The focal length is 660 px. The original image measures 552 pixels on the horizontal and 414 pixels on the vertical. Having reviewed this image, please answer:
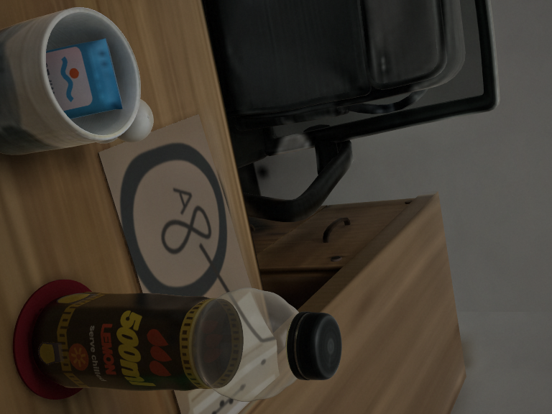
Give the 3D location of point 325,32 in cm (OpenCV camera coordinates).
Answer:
(9.4, -33.3, 125.9)

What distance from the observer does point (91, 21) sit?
455mm

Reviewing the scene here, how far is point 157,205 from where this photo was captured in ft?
2.060

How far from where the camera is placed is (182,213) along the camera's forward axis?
660mm

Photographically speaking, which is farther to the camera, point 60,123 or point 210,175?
point 210,175

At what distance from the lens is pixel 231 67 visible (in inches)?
51.15

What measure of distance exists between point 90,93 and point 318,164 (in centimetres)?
95.7

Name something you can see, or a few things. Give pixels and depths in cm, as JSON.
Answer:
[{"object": "plastic bottle", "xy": [212, 342], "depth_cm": 40.2}]

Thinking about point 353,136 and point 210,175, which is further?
point 353,136

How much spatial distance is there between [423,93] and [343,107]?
0.544 feet

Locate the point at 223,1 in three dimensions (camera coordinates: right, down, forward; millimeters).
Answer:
(-101, -399, 1281)

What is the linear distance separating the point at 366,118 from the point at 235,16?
13.85 inches

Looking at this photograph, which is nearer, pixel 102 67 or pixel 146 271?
pixel 102 67

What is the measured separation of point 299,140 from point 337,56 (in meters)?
0.246

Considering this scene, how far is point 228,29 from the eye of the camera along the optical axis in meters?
1.288

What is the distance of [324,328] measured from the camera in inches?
15.57

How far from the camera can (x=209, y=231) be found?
0.694 metres

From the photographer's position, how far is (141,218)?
23.89 inches
